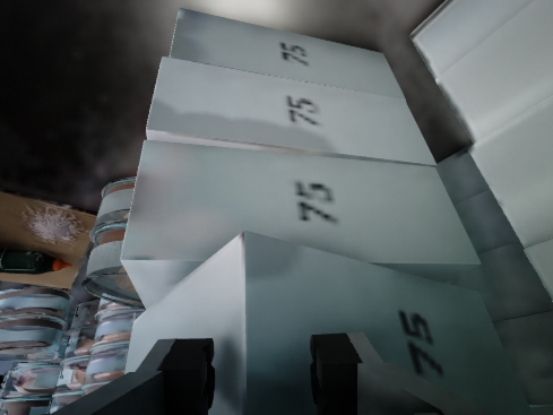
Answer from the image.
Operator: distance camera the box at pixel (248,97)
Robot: 179 millimetres
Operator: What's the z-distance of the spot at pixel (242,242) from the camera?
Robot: 98 millimetres
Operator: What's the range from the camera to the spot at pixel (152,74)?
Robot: 262 millimetres
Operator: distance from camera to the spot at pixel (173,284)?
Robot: 140 millimetres
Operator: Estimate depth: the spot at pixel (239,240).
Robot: 100 millimetres
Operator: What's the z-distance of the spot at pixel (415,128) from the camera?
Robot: 205 millimetres
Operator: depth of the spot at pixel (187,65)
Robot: 182 millimetres
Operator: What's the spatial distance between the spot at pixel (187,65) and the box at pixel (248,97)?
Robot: 43 millimetres
